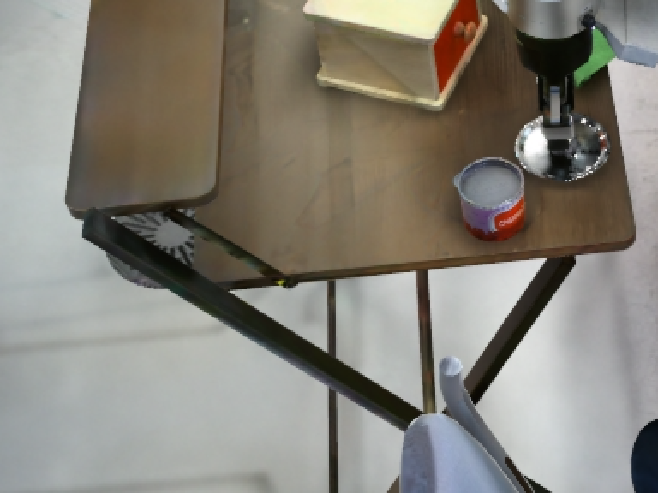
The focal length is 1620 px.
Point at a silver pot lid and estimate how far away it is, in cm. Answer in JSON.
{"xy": [585, 163], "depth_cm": 166.0}
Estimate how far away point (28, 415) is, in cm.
242.4
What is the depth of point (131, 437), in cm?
237.8
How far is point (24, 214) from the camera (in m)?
2.694
